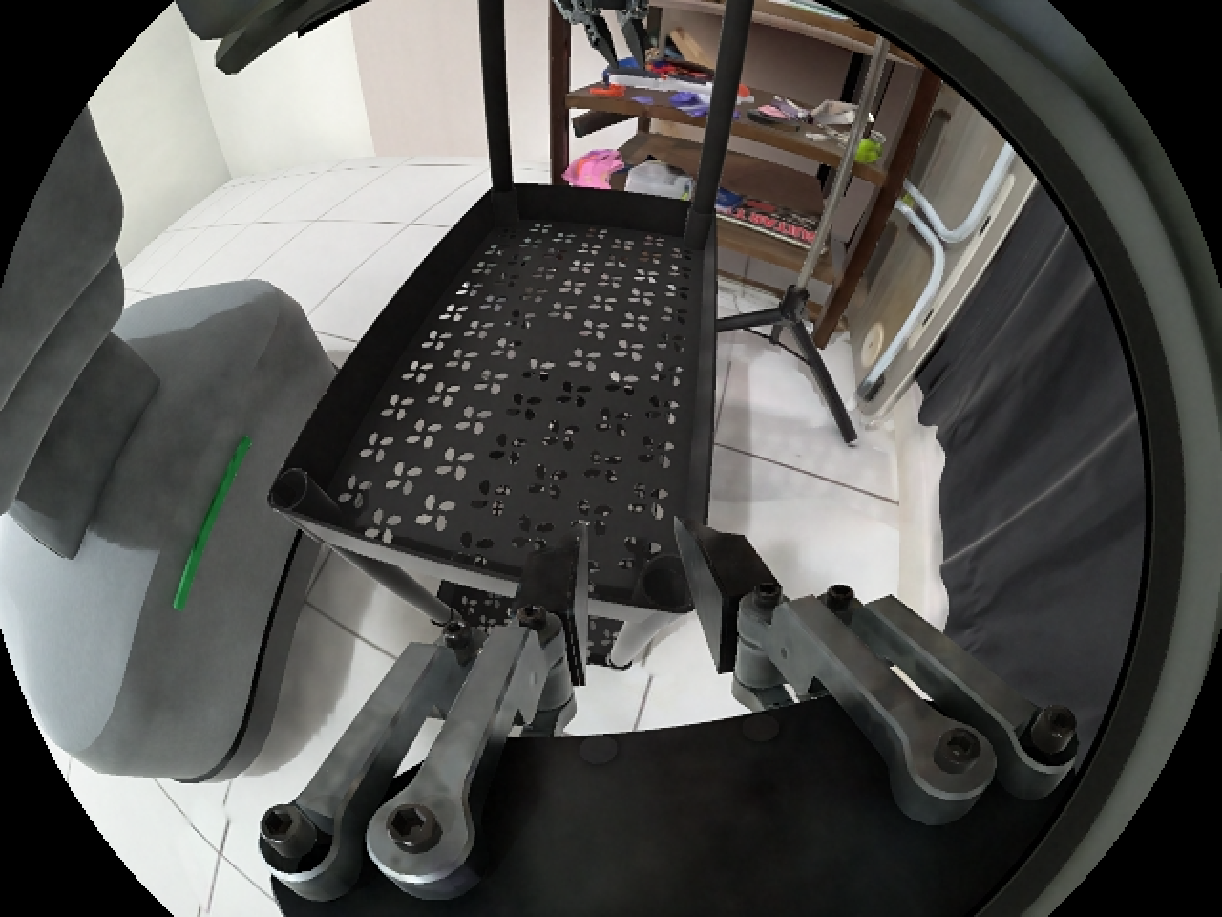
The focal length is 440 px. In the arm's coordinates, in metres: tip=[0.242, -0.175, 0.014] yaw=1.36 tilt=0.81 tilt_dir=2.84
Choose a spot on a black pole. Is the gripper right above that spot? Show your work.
Black pole: pixel (730, 60)
Spot straight below the gripper: (618, 578)
Error right in the image ≈ 0.087 m
Error up in the image ≈ 0.267 m
Image right, in the arm's axes = (cos(yaw), sin(yaw)) = (cos(1.36), sin(1.36)) = (0.209, 0.978)
Image up, in the arm's axes = (-sin(yaw), cos(yaw)) = (-0.978, 0.209)
Move = error right · image right + error up · image up = 0.087 · (0.209, 0.978) + 0.267 · (-0.978, 0.209) = (-0.243, 0.141) m
Target = tip + move = (0.242, -0.175) + (-0.243, 0.141) = (-0.001, -0.034) m
Length of the move = √((-0.243)² + 0.141²) = 0.281 m
Lined up (within 0.02 m)? 0.281 ≥ 0.02, so no
